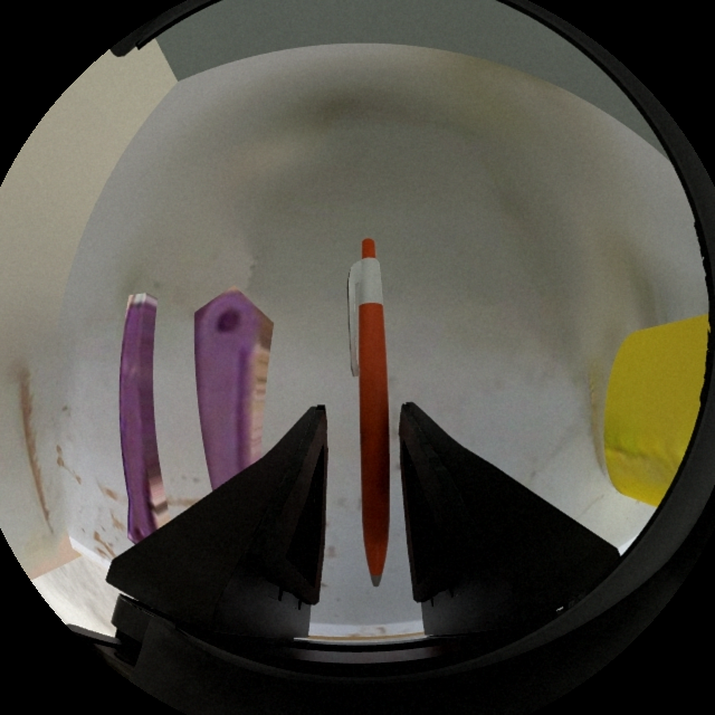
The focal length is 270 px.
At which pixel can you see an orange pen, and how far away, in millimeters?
[379,419], 91 millimeters

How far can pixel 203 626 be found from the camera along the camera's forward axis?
1.8cm

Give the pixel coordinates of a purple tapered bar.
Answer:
(140, 420)

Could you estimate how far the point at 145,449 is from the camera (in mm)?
91

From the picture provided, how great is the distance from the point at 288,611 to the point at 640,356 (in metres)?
0.177

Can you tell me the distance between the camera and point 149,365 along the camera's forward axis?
10.1 cm

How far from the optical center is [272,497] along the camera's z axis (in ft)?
0.144

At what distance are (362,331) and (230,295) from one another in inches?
2.12

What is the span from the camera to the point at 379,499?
0.087m

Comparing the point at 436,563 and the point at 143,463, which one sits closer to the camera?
the point at 436,563

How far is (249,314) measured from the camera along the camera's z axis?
0.097 metres

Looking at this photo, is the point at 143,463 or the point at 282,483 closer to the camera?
the point at 282,483

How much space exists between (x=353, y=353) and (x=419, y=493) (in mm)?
52

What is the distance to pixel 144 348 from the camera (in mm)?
98

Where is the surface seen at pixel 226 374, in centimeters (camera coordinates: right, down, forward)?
(-4.9, 0.6, 9.4)

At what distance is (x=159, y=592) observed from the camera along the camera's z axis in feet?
0.064

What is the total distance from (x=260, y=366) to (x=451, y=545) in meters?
0.083

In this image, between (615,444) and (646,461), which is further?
(615,444)

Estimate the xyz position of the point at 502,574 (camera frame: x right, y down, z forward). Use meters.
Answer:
(0.019, 0.029, 0.025)
